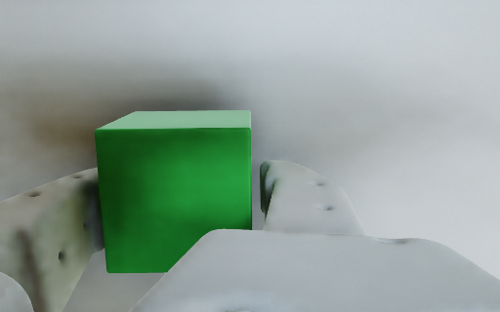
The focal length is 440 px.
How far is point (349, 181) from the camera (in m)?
0.108
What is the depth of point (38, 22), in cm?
10.0
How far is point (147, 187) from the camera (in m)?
0.071
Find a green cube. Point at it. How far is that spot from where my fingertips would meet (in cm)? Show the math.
Where the fingertips would meet: at (211, 176), depth ≈ 9.5 cm
Green cube: at (147, 176), depth ≈ 7.1 cm
Ahead = object depth − fingertip depth = 7.1 − 9.5 = -2.4 cm
Right of the fingertips ≈ -0.8 cm
Down from the fingertips ≈ -0.1 cm
Total distance = √(ahead² + right² + down²) = √((-2.4)² + (-0.8)² + (-0.1)²) = 2.5 cm
